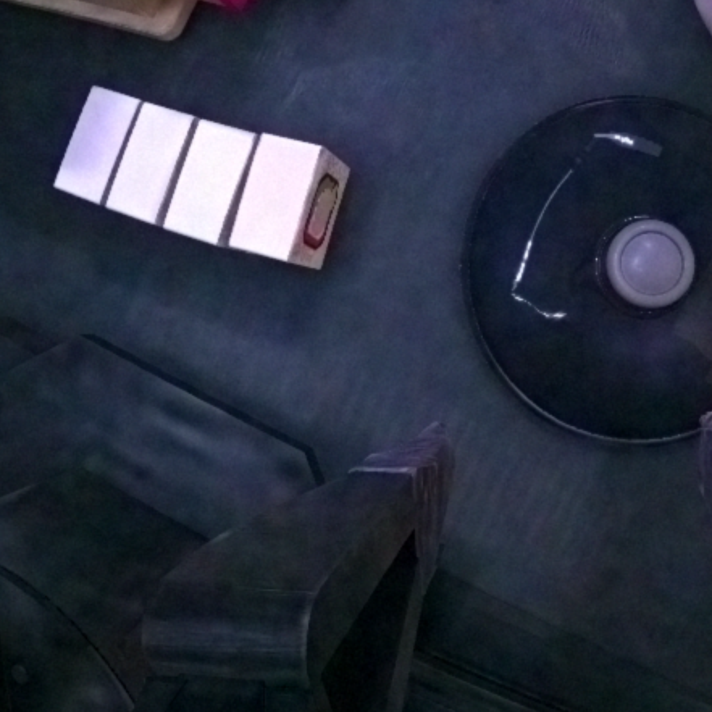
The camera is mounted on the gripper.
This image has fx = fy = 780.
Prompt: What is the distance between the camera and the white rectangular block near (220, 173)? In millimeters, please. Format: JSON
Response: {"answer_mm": 237}

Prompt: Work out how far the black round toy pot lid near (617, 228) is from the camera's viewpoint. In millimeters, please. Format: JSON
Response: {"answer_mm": 231}

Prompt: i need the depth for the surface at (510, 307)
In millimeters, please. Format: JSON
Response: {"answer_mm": 244}

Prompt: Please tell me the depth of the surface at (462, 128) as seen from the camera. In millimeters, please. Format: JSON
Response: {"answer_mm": 257}

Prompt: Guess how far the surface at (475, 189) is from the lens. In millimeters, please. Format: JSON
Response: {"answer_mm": 257}

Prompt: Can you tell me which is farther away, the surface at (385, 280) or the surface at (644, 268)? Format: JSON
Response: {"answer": "surface at (385, 280)"}

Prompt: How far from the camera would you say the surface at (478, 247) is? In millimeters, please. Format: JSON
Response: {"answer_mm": 248}

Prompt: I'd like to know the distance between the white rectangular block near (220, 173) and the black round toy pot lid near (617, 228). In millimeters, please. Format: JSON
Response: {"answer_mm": 124}

